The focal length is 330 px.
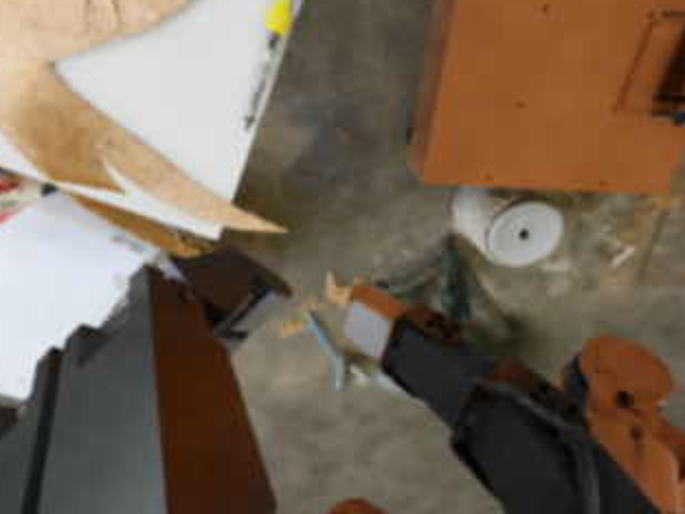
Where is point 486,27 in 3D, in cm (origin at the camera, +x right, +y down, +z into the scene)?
(29.3, -48.7, 65.8)

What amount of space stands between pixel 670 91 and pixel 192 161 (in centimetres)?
95.1

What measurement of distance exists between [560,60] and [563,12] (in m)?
0.09

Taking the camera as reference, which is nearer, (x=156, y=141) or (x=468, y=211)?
(x=156, y=141)

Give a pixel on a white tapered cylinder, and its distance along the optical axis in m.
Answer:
[503, 225], 0.992 m

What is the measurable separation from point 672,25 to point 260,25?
2.831 ft

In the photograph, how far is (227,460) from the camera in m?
0.07

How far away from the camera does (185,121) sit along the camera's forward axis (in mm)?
376

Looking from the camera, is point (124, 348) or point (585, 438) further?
point (585, 438)

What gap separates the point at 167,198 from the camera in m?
0.42

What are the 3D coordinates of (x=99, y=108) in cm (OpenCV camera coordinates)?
(-29.7, -18.4, 35.9)

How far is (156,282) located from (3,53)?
46.9 centimetres

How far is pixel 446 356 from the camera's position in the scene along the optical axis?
15.3cm

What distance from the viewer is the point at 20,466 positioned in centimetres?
7.4

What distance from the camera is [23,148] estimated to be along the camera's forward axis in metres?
0.38

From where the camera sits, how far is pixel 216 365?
83 millimetres

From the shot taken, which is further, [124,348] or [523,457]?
[523,457]

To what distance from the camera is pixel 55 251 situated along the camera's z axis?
0.57m
